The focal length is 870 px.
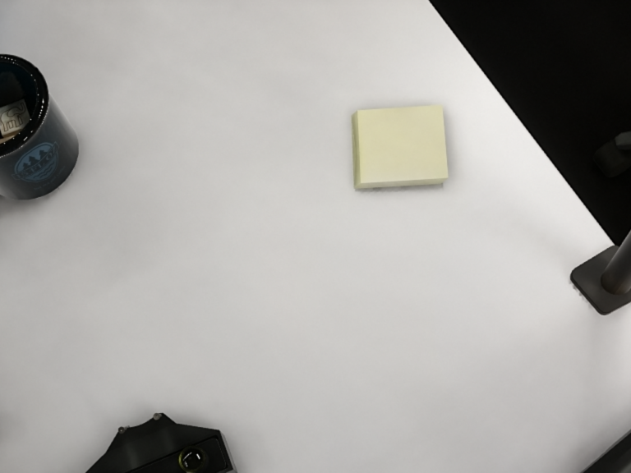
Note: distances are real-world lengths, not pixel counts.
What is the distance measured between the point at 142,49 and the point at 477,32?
1047 millimetres

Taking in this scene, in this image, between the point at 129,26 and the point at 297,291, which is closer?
the point at 297,291

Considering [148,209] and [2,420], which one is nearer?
[2,420]

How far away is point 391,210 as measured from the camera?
77.3cm

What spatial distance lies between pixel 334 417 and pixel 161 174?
0.278m

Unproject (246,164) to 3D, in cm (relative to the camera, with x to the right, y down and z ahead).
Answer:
(-6.4, -6.7, 80.2)

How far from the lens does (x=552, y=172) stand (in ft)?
2.541

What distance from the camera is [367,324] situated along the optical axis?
73.4cm

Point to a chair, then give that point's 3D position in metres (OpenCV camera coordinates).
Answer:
(605, 158), at (0.521, -0.141, 1.569)

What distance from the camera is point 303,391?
0.717 m

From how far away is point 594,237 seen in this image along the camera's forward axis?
748 mm

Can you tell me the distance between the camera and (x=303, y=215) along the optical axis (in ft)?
2.552

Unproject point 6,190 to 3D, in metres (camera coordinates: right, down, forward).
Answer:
(-0.283, -0.042, 0.788)

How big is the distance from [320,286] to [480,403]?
0.165 meters

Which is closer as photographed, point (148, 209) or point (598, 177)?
point (148, 209)

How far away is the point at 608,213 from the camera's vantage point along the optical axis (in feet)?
5.192

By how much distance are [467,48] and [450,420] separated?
3.883ft

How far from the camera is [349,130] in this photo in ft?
2.648
